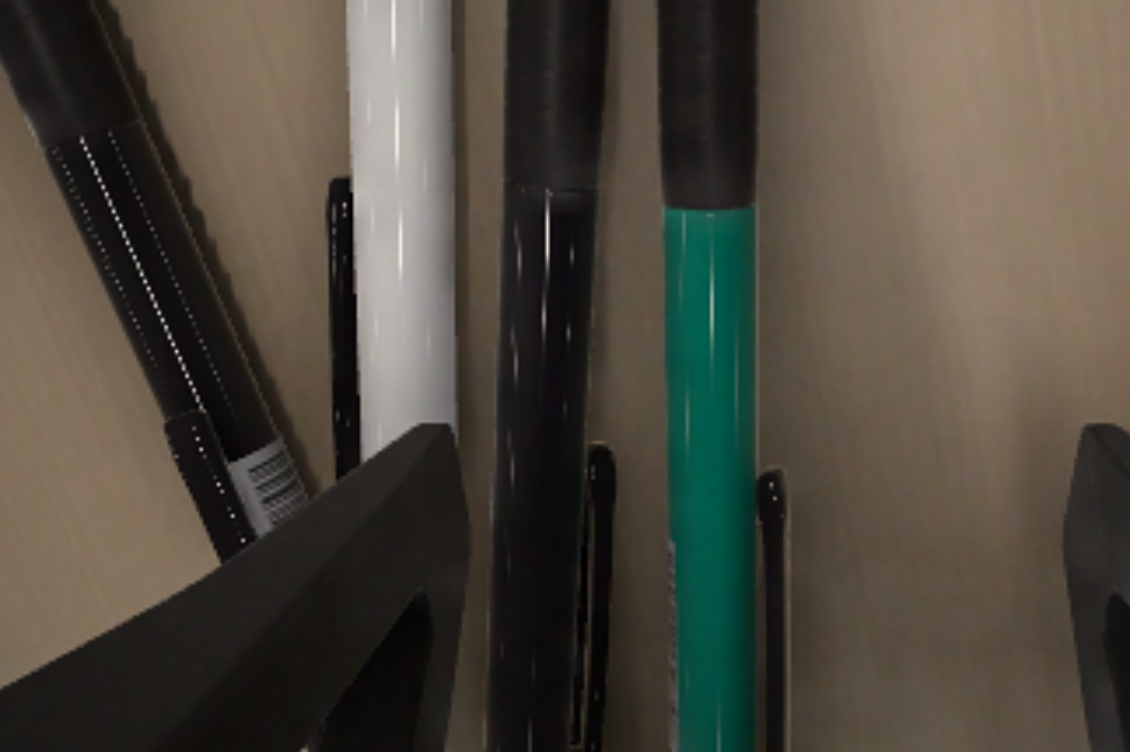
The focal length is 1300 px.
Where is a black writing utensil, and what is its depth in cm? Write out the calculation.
Location: (61, 50)
Edge pixels: (46, 164), (139, 122)
Size in pixels = sqrt((139 - 46)^2 + (164 - 122)^2) = 102 px
Actual size ≈ 1.0 cm
Distance = focal length * actual size / size in pixels = 1300 * 1.0 / 102 = 12.7 cm
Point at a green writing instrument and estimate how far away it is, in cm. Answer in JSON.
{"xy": [718, 655], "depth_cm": 15.2}
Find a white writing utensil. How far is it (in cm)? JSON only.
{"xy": [383, 358], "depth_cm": 14.2}
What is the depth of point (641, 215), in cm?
14.8
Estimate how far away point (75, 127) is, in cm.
13.5
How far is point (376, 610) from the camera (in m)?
0.09
